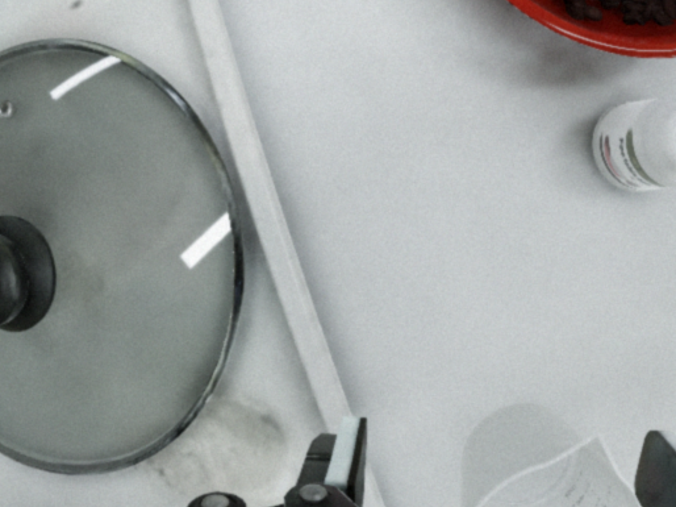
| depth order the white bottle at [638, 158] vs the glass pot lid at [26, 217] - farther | glass pot lid |
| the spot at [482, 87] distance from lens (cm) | 27.6 |
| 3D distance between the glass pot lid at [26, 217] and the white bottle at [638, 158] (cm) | 28.6 |
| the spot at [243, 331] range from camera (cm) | 29.9 |
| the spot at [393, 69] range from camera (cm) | 28.0 |
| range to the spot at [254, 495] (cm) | 31.0 |
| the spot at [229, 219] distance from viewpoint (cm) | 28.0 |
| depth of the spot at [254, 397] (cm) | 30.2 |
